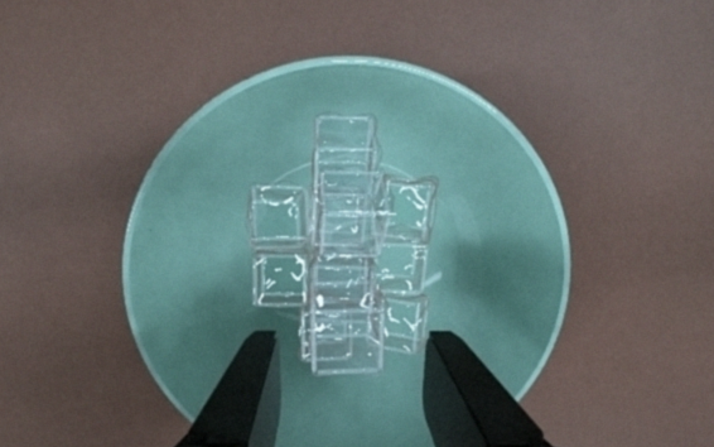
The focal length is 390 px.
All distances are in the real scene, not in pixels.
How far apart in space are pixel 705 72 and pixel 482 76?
0.091m

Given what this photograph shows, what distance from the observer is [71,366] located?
0.576 ft

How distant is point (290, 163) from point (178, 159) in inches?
1.99

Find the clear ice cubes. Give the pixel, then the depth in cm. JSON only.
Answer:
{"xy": [360, 326], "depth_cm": 10.3}

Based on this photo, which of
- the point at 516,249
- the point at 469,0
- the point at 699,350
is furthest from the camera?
the point at 699,350

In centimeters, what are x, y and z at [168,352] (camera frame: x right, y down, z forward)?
(-6.5, 4.5, 12.3)

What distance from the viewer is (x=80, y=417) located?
0.594 ft

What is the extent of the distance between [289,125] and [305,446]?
0.385 ft

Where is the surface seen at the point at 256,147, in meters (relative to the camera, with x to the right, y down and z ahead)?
(-0.039, -0.027, 0.141)

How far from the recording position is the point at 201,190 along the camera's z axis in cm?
13.5

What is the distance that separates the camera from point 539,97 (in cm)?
17.1

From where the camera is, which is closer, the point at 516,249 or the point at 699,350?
the point at 516,249

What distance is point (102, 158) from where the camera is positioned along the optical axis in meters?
0.159

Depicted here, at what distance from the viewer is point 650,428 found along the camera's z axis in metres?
0.208

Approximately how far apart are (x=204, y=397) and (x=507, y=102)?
16.5 centimetres

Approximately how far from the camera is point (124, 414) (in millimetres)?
183

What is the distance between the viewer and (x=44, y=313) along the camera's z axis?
0.170 metres

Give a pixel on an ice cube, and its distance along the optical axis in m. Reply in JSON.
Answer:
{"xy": [341, 197], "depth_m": 0.114}
